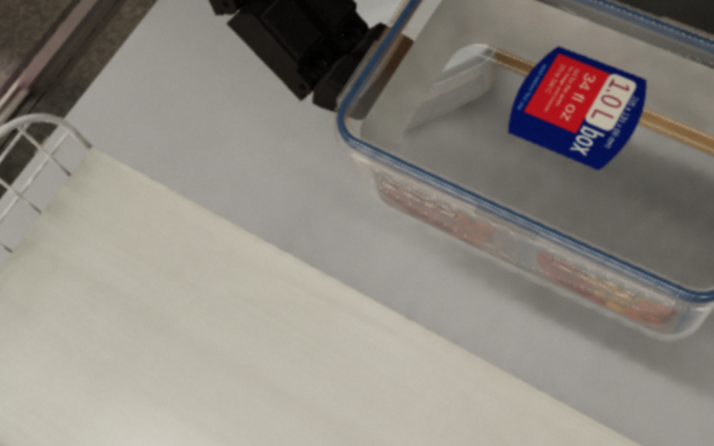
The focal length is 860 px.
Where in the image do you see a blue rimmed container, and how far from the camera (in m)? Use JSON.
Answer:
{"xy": [644, 181], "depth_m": 0.353}

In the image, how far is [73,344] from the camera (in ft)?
1.375

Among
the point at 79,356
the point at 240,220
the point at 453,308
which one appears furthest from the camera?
the point at 240,220

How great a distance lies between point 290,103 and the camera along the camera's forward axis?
2.309 feet

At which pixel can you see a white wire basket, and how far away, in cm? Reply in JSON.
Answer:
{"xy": [197, 403], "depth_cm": 39.5}

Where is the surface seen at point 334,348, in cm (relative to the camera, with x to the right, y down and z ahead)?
(-1.0, 5.8, 39.3)

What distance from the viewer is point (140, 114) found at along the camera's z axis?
2.384 ft

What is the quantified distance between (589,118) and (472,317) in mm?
258

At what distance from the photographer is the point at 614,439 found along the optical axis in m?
0.352

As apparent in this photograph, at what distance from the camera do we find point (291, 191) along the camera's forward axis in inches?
26.36

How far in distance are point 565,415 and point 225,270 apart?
0.575 feet

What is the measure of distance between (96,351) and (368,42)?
0.669ft

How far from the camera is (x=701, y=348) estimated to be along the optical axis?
560 millimetres

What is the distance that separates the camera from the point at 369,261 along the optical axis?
0.632 meters

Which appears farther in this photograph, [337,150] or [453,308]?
[337,150]

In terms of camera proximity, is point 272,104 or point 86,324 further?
point 272,104

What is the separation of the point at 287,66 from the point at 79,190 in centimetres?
12.6

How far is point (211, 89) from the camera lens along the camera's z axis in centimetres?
72.4

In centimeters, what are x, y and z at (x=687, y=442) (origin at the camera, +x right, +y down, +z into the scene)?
(21.6, 14.3, 53.6)
